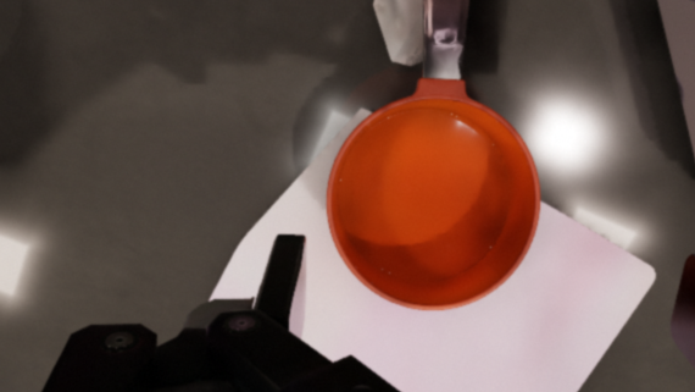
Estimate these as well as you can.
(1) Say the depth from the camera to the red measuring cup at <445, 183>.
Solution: 0.26 m.
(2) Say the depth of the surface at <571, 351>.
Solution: 0.30 m.
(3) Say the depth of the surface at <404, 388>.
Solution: 0.30 m.
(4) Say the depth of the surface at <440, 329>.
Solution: 0.29 m.
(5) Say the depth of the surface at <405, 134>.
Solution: 0.26 m.
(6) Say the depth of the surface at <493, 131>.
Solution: 0.25 m.
